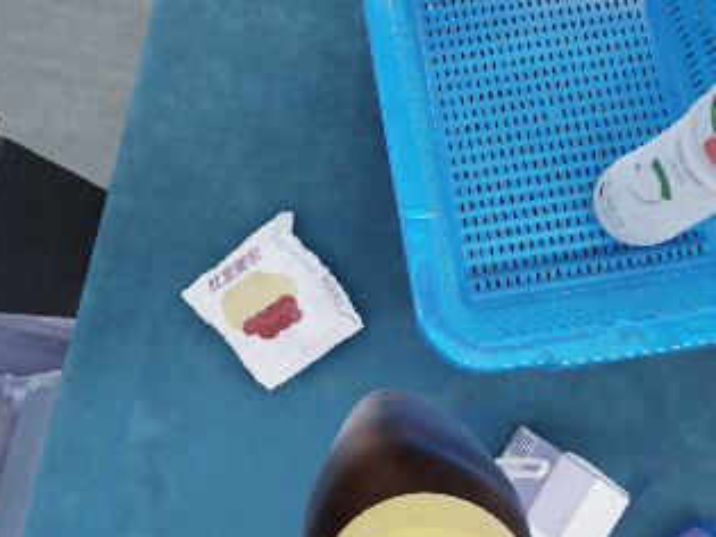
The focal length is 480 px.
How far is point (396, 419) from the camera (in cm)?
12.7
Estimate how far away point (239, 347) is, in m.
0.333
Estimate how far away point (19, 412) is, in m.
0.507
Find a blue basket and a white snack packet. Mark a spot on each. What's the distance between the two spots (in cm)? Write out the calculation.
Blue basket: pixel (628, 312), depth ≈ 27.7 cm
White snack packet: pixel (294, 331), depth ≈ 33.3 cm
Gap across the image ≈ 20.3 cm
Depth gap = 33.3 − 27.7 = 5.6 cm
Straight-line distance = √(gap across the image² + depth gap²) = √(20.3² + 5.6²) = 21.1 cm
